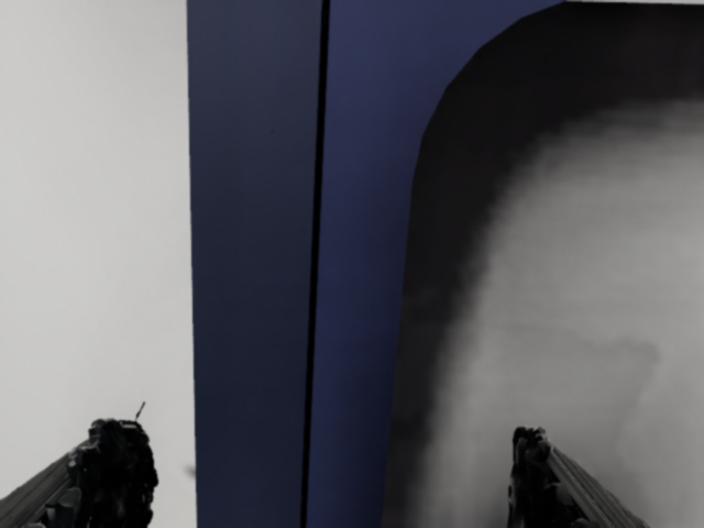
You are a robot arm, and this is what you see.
[INFO] the spot at column 199, row 435 depth estimate (centimetres): 6.6
[INFO] the spot at column 655, row 94 → the spot at column 481, row 249 length (centimetres): 3.8
[INFO] farther item, the spot at column 252, row 388 vs the spot at column 655, row 94: spot at column 655, row 94
[INFO] the spot at column 437, row 400 minus the spot at column 624, row 227 depth (centimetres): 2.0
[INFO] viewer distance to the spot at column 481, row 249 (centimetres): 12.9
[INFO] camera-to-spot at column 41, row 334 distance (centimetres): 16.4
[INFO] measured distance the spot at column 41, row 334 to the spot at column 252, row 388 (centimetres): 11.7
